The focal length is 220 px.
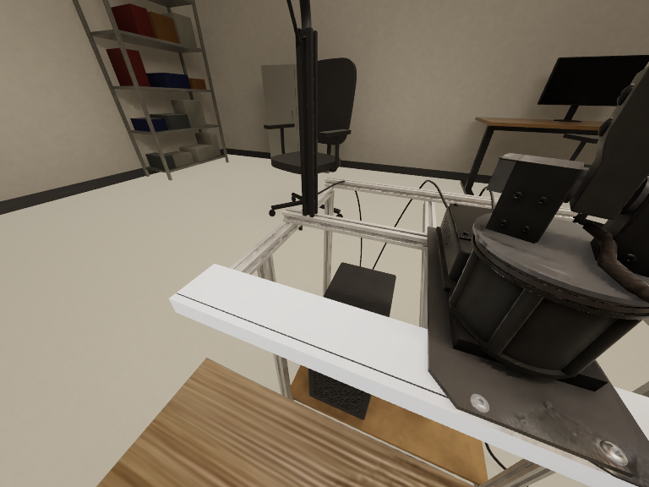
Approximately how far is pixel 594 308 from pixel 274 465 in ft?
0.588

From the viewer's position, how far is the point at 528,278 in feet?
0.411

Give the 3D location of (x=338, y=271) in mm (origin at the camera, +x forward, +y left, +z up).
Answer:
(616, -39, -78)

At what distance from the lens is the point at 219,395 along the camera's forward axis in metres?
0.137

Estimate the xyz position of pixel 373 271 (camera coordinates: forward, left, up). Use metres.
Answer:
(0.618, -0.138, -0.079)

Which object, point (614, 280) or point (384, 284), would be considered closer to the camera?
point (614, 280)

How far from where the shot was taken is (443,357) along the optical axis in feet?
0.548

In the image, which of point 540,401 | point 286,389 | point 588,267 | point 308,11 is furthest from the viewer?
point 286,389

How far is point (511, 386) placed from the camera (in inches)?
5.92

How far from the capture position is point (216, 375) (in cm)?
14.7

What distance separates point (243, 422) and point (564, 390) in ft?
0.684

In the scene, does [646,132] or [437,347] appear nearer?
[646,132]

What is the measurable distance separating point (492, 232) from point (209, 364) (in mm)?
216

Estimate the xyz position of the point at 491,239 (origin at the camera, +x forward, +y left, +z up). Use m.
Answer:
(0.145, -0.109, 0.002)

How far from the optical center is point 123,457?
0.370 ft

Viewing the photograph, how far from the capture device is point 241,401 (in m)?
0.135

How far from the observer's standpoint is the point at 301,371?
2.237 feet

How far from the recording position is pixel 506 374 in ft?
0.514

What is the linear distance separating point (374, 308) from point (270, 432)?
0.417m

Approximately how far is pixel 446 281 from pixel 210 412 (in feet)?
0.706

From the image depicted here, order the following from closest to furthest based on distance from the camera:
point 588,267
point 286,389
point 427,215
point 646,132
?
point 646,132
point 588,267
point 427,215
point 286,389

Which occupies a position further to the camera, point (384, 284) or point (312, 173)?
point (384, 284)

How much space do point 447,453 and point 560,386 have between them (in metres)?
0.567
